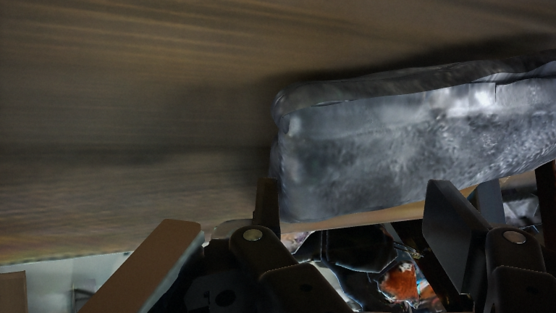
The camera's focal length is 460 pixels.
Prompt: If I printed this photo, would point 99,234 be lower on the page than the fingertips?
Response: yes

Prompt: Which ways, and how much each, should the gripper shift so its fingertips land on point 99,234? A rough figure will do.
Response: left: 11 cm, then down: 4 cm, then forward: 5 cm

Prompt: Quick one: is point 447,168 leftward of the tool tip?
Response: no

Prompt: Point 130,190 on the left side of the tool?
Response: yes

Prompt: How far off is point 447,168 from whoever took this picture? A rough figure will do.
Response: around 21 cm

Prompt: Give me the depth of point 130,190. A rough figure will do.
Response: around 21 cm

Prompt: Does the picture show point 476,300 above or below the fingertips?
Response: below

